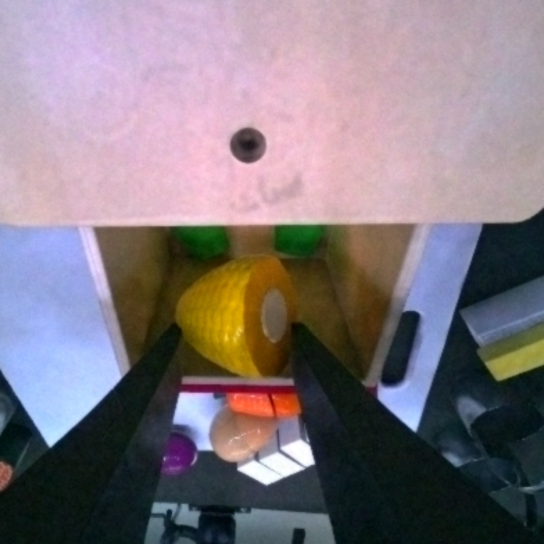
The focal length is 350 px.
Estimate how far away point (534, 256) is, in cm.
22.7
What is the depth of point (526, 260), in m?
0.229
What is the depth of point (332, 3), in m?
0.069
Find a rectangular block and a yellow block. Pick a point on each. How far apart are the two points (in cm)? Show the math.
Rectangular block: pixel (536, 303), depth ≈ 22.4 cm
Yellow block: pixel (503, 358), depth ≈ 22.2 cm
Gap in the image plane ≈ 4.2 cm
Depth gap = 22.4 − 22.2 = 0.2 cm
Total distance = √(gap in the image plane² + depth gap²) = √(4.2² + 0.2²) = 4.2 cm
